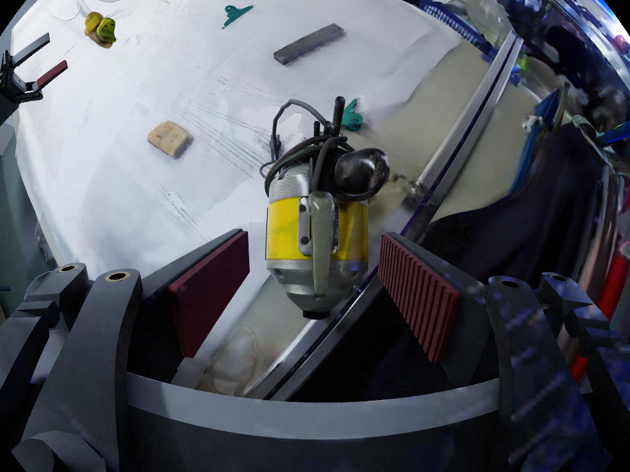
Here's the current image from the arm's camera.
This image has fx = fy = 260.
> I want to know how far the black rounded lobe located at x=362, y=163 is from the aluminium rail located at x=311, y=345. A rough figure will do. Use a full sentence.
The aluminium rail located at x=311, y=345 lies at a distance from the black rounded lobe located at x=362, y=163 of about 42 centimetres.
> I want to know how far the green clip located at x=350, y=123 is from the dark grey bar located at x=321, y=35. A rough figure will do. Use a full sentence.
The dark grey bar located at x=321, y=35 lies at a distance from the green clip located at x=350, y=123 of about 34 centimetres.
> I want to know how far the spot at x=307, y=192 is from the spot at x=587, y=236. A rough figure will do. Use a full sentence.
The spot at x=587, y=236 lies at a distance from the spot at x=307, y=192 of about 91 centimetres.
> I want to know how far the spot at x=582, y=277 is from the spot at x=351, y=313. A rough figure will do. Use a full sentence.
The spot at x=351, y=313 lies at a distance from the spot at x=582, y=277 of about 66 centimetres.
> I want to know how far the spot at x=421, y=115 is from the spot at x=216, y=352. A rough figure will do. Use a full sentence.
The spot at x=216, y=352 lies at a distance from the spot at x=421, y=115 of about 76 centimetres.
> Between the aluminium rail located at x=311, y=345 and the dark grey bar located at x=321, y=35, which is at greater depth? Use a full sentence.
Between the aluminium rail located at x=311, y=345 and the dark grey bar located at x=321, y=35, the object deeper in the scene is the dark grey bar.
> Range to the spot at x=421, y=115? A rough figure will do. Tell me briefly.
The depth of the spot at x=421, y=115 is 58 centimetres.
